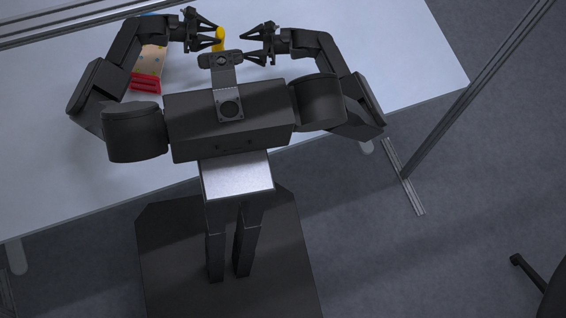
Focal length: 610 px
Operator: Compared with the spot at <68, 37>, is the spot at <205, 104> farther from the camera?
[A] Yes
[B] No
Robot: [B] No
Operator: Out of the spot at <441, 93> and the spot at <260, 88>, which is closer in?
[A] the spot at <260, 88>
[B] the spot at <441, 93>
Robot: [A] the spot at <260, 88>
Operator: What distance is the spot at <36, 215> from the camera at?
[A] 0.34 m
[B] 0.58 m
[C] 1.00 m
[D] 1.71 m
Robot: [D] 1.71 m
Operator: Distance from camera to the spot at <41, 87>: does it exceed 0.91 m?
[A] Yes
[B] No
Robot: [A] Yes
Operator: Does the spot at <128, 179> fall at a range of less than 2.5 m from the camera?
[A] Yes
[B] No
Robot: [A] Yes
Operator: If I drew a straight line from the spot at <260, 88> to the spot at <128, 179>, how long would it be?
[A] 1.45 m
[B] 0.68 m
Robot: [B] 0.68 m
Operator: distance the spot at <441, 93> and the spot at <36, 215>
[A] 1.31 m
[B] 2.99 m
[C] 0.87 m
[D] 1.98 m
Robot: [A] 1.31 m
